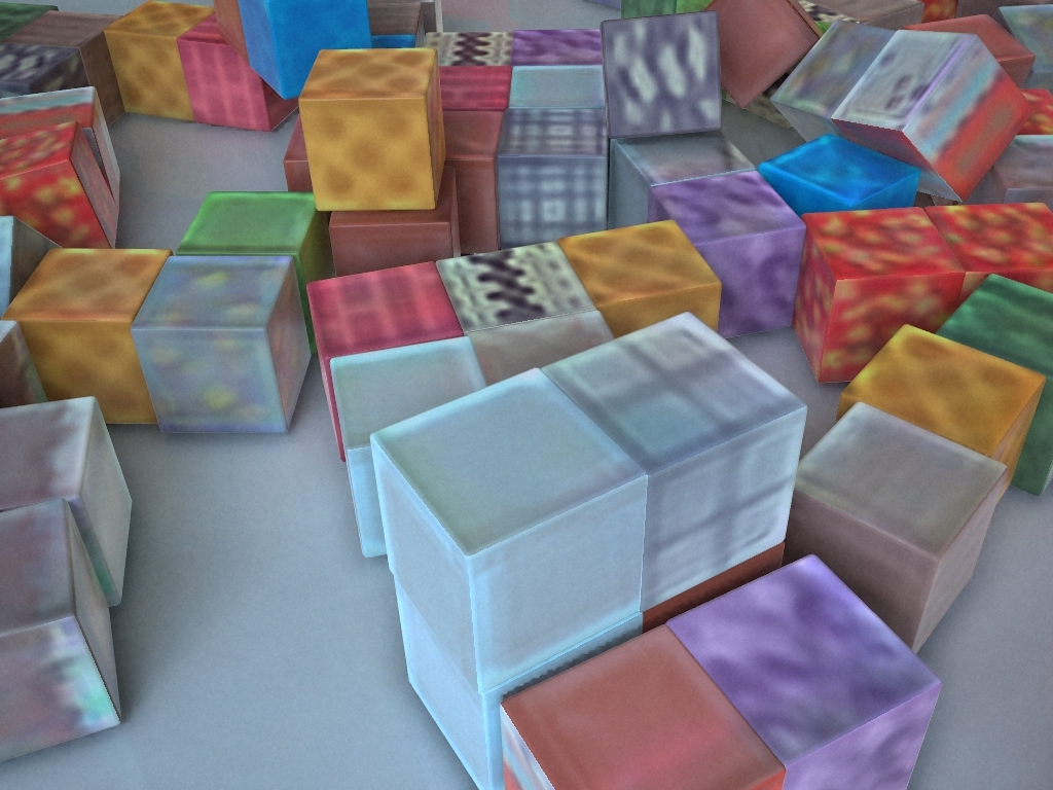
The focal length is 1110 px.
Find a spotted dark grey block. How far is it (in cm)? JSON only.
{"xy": [642, 98], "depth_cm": 19.5}
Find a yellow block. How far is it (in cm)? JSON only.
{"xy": [391, 166], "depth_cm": 18.0}
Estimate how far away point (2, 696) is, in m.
0.12
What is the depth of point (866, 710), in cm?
10.8
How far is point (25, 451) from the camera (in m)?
0.14
